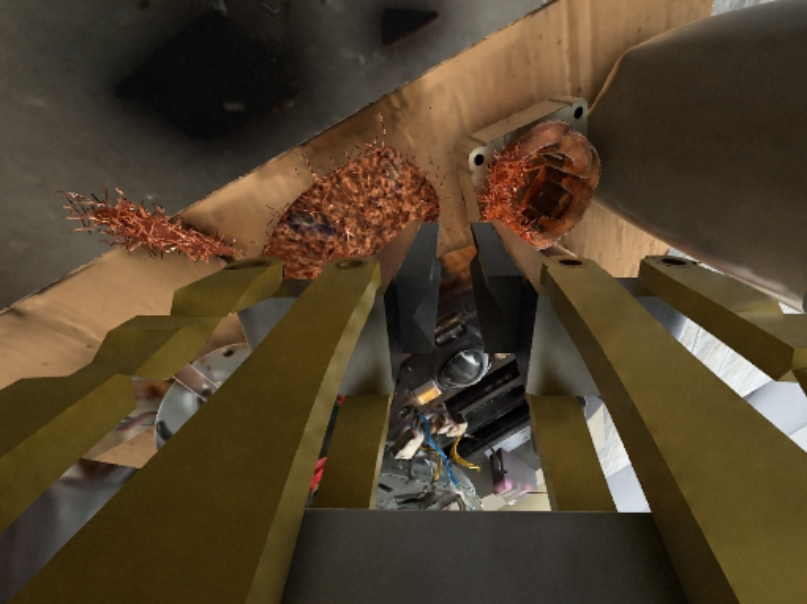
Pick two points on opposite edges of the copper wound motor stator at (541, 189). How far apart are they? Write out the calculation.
Real size ≈ 7.7 cm
Opposite edges: (509, 116), (562, 236)
Apparent size = √((562 - 509)² + (236 - 116)²) = 131 px
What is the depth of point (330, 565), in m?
0.02
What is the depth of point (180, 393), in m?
0.19
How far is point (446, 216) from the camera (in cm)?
22.4
